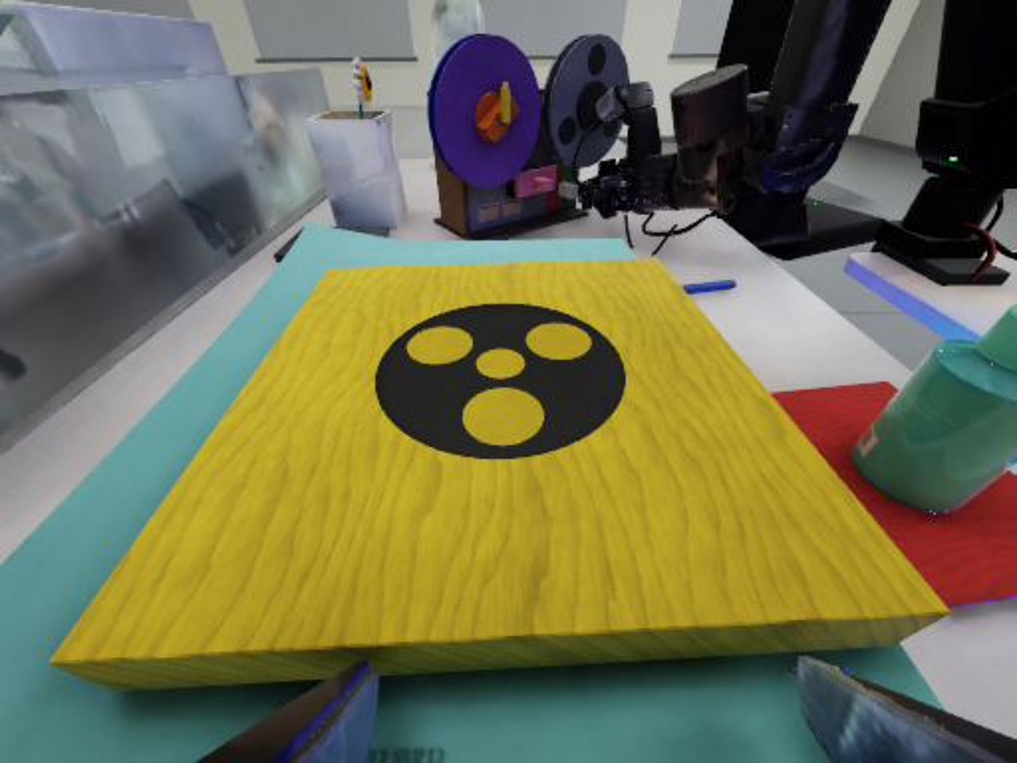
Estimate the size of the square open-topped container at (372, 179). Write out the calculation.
Physical size ≈ 14.8 cm
Edge pixels: (346, 111), (367, 226)
Size in pixels = sqrt((367 - 346)^2 + (226 - 111)^2) = 117 px
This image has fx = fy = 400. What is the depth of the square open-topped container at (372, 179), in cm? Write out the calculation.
Depth = focal length * physical size / size in pixels = 400 * 14.8 / 117 = 50.6 cm
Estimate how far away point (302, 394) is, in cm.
10.5
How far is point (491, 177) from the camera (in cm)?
44.1
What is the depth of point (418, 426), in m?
0.095
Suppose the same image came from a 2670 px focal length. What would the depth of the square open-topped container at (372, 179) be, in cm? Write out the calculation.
Depth = focal length * physical size / size in pixels = 2670 * 14.8 / 117 = 337.7 cm
